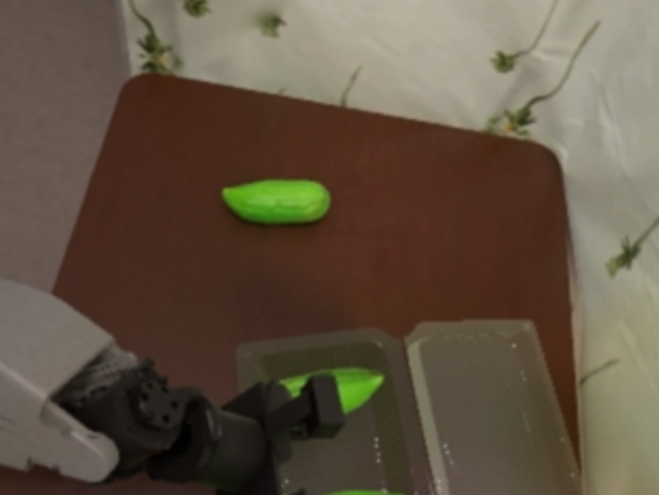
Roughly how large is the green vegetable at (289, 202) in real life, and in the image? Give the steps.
True size ≈ 12.2 cm
Opposite edges: (225, 202), (329, 202)
Size in the image = 329 - 225 = 104 px
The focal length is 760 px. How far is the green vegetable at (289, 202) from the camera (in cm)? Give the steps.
Distance = focal length × true size / size in the image = 760 × 12.2 / 104 = 89.2 cm
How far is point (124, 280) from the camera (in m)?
0.848
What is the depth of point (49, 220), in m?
1.644
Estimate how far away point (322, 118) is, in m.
1.023
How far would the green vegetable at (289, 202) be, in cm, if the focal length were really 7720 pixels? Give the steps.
Distance = focal length × true size / size in the image = 7720 × 12.2 / 104 = 905.6 cm
